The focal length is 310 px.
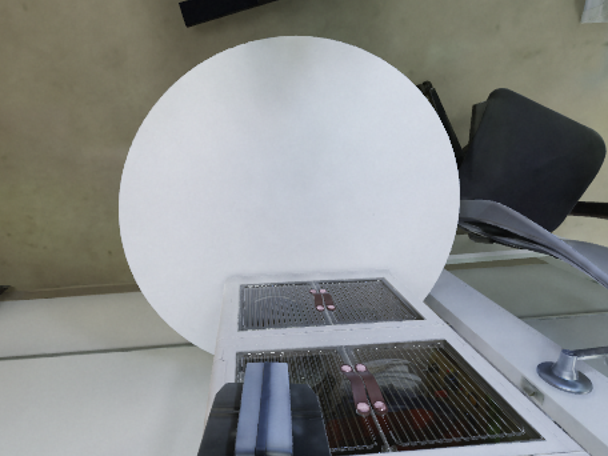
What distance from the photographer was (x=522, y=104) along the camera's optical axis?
1.144m

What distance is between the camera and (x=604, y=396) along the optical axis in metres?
0.729

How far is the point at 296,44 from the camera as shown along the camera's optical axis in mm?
709

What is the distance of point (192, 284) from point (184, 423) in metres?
0.351

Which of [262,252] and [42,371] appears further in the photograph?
[42,371]

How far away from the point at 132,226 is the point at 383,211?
66.6cm

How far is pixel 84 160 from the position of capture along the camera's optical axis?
1.315 metres

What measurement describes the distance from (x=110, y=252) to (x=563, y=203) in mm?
1943

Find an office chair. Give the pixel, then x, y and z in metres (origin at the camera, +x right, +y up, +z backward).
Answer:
(538, 148), at (0.793, 0.272, -1.179)

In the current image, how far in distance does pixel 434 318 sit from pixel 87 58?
5.232ft

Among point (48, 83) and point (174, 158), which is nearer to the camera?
point (174, 158)

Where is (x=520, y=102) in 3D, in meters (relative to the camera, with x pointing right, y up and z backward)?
(0.716, 0.423, -1.143)

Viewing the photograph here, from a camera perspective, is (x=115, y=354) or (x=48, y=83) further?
(x=48, y=83)

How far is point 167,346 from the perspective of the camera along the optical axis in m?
1.029

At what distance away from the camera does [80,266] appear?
1.443 metres

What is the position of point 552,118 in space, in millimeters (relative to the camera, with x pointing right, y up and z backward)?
(841, 377, -1182)

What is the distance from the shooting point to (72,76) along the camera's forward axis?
3.992 ft

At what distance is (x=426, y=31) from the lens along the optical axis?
1.446m
